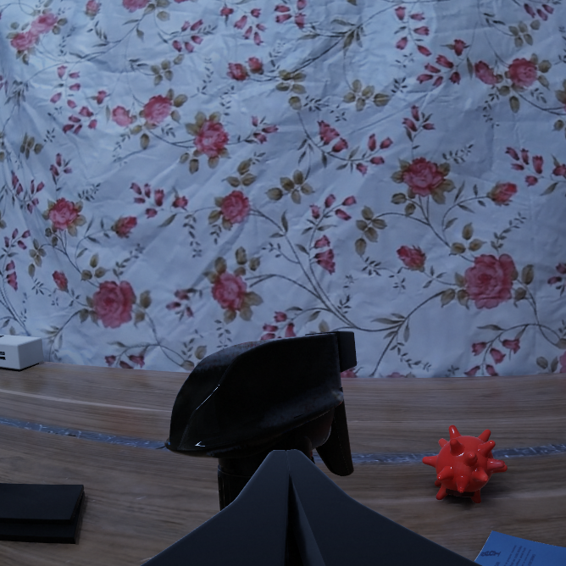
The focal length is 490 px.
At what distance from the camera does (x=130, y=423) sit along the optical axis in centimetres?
54.5

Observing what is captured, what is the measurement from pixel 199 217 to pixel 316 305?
22.8cm

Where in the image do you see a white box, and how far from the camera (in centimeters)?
[30,352], 76.7 centimeters

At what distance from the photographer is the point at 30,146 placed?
2.577 feet

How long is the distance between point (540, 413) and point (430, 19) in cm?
58.9

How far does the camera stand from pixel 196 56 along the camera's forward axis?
0.74 meters

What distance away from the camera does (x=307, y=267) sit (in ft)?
2.39

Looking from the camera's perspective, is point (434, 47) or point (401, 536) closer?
point (401, 536)

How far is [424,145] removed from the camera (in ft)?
2.24

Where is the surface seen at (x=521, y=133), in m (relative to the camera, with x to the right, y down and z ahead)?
(0.367, -0.227, 0.663)

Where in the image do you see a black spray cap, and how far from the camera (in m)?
(296, 374), 0.153 m

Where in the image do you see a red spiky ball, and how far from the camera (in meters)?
[476, 463], 0.344 meters

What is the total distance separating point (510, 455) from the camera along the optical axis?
426 millimetres

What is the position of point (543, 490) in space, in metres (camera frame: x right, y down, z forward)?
(0.225, 0.179, 0.353)

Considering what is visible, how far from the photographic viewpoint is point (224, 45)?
72.4cm

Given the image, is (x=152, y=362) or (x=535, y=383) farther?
(x=152, y=362)

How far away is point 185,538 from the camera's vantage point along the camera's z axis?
1.90 inches

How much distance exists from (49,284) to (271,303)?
0.42m

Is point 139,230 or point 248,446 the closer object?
point 248,446

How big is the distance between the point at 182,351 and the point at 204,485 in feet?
1.25
